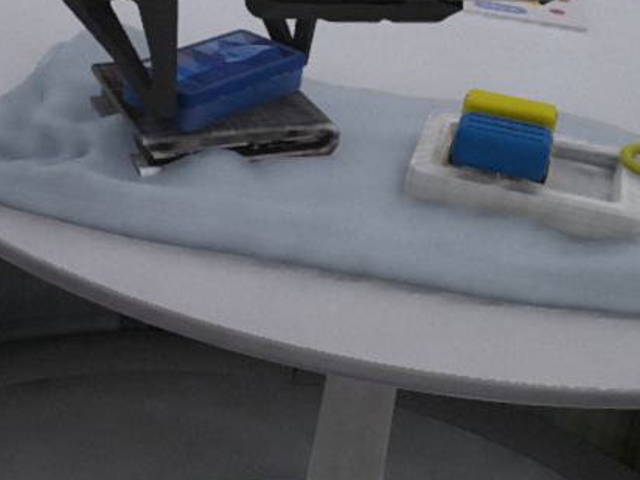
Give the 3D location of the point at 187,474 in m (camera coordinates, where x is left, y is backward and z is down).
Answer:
(0.160, -1.384, 0.281)

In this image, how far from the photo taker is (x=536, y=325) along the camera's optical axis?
0.505m

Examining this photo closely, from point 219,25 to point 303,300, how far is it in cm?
32.4

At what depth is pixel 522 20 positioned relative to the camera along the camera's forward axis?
2.781 feet

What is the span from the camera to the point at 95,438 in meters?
1.416

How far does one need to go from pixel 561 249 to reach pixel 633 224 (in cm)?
3.5

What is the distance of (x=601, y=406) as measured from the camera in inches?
18.69

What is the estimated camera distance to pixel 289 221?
0.518m

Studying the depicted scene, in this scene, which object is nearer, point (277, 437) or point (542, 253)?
point (542, 253)

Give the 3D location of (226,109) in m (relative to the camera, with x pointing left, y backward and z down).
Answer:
(0.047, -0.564, -0.065)

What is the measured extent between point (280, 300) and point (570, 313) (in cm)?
13.1

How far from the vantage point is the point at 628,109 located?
726 millimetres

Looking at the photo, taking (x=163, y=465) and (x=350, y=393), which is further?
(x=163, y=465)

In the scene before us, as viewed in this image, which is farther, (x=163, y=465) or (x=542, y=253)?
(x=163, y=465)

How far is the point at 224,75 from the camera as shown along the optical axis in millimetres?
564

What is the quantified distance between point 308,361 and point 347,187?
114 mm

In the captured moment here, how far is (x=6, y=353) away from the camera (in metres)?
1.448
